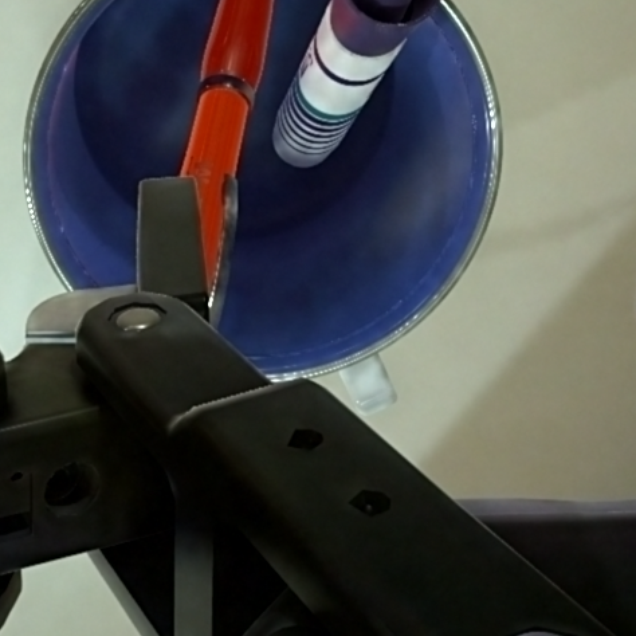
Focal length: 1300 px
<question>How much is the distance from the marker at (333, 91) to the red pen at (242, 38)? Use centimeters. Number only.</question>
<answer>3.8</answer>
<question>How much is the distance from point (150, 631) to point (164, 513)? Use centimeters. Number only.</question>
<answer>1.2</answer>
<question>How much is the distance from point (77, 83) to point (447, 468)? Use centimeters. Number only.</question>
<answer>15.8</answer>
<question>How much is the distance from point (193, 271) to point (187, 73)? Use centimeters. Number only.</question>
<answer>21.2</answer>
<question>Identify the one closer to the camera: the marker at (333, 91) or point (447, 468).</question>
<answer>marker at (333, 91)</answer>
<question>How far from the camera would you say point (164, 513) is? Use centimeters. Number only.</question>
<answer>12.6</answer>
